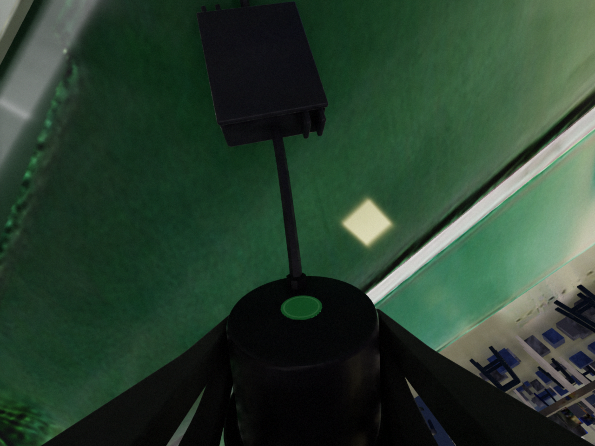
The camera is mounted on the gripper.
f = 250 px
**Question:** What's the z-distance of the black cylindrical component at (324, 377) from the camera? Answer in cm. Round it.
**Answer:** 7 centimetres or so.

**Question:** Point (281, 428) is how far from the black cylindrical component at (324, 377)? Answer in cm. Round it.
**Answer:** approx 2 centimetres

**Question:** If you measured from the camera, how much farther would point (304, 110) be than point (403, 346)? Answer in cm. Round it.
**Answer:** Approximately 5 centimetres.

